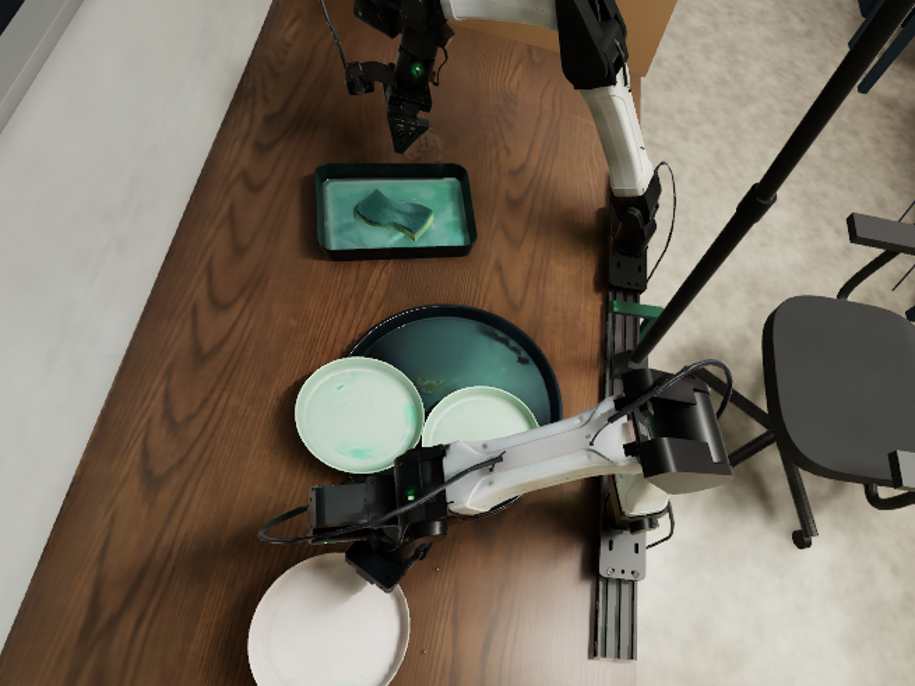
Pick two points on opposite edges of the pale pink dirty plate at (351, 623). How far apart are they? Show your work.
Physical size ≈ 18.5 cm
Edge pixels: (260, 600), (392, 678)
Size in pixels = √((392 − 260)² + (678 − 600)²) = 153 px
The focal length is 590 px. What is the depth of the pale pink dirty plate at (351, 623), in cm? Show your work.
Distance = focal length × physical size ÷ size in pixels = 590 × 18.5 ÷ 153 = 71.3 cm
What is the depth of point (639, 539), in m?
0.880
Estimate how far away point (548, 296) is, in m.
1.074
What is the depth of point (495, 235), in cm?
110.7
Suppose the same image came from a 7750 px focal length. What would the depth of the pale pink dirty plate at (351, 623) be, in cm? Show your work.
Distance = focal length × physical size ÷ size in pixels = 7750 × 18.5 ÷ 153 = 937.1 cm
